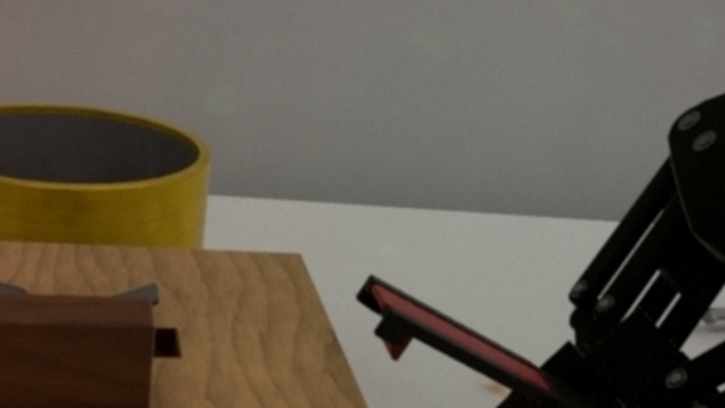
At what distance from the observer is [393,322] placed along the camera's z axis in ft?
0.635

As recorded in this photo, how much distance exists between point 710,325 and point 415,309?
29.8 cm

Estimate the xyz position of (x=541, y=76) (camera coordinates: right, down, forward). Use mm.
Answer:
(83, -60, 564)

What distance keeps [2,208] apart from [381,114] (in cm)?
29.0

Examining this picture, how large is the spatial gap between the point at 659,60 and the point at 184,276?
0.395m

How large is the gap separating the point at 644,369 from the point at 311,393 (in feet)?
0.239

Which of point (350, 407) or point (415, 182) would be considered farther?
point (415, 182)

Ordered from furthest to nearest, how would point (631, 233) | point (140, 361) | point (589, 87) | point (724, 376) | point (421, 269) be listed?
1. point (589, 87)
2. point (421, 269)
3. point (631, 233)
4. point (724, 376)
5. point (140, 361)

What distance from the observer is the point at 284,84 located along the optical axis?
21.50 inches

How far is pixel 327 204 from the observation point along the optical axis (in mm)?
556

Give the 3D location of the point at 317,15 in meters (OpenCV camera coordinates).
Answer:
(-0.020, -0.083, 0.538)

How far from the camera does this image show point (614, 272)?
237 mm

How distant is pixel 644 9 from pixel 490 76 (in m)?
0.078

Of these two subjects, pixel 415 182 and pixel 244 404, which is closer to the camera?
pixel 244 404

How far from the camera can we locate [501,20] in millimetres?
552

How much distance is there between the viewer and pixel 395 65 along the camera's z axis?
0.551 m

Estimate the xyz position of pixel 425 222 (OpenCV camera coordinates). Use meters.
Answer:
(0.029, 0.008, 0.549)

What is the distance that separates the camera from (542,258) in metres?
0.521

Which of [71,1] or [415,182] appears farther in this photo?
[415,182]

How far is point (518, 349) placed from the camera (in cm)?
42.7

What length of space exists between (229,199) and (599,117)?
0.179 meters

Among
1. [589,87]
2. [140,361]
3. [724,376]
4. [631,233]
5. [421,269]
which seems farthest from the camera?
[589,87]

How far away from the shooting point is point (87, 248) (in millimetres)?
232
